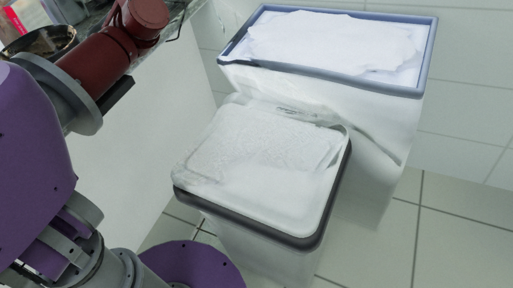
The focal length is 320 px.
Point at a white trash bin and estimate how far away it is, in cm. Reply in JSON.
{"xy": [252, 172], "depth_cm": 92.7}
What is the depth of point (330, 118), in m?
1.035
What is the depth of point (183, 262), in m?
1.162
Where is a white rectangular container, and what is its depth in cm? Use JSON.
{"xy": [352, 52], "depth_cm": 97.2}
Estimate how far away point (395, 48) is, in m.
0.957
